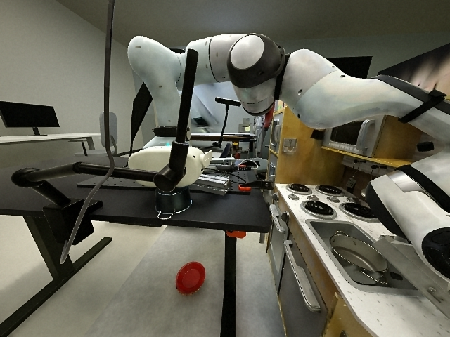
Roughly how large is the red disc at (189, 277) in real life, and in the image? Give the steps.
Actual size ≈ 17.8 cm
Edges: (175, 277), (205, 277)
Size in the image = 205 − 175 = 30 px
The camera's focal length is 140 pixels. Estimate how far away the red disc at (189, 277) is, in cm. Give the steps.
Depth = focal length × actual size ÷ size in the image = 140 × 17.8 ÷ 30 = 83.1 cm
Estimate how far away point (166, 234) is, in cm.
121.7
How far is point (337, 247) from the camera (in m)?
0.489
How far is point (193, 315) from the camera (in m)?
0.702
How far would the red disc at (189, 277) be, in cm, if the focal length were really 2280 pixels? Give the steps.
Depth = focal length × actual size ÷ size in the image = 2280 × 17.8 ÷ 30 = 1352.8 cm
